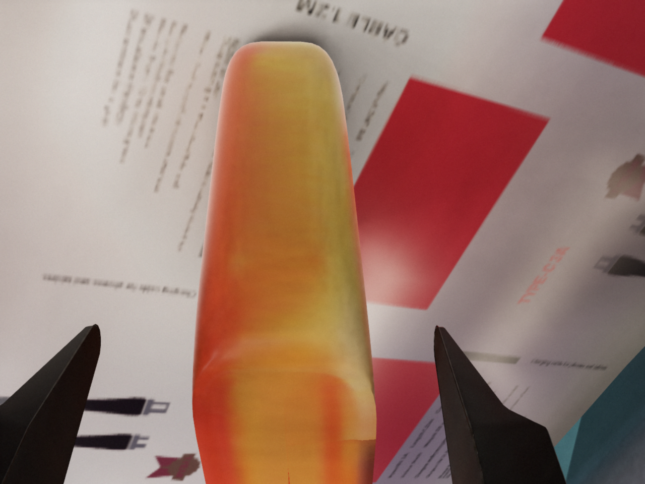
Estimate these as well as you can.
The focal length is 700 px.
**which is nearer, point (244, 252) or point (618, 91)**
Between point (244, 252) and point (618, 91), the lens is nearest to point (244, 252).

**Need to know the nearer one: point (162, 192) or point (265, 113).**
Measured from the camera, the closer of point (162, 192) and point (265, 113) is point (265, 113).

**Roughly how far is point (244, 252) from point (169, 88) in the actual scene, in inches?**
The vector from point (244, 252) to point (169, 88) has a length of 3.4 inches.

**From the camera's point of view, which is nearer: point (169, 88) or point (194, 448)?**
Between point (169, 88) and point (194, 448), the one that comes first in depth is point (169, 88).

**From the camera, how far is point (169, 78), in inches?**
From the viewpoint of this photo, point (169, 78) is 7.4 inches away.

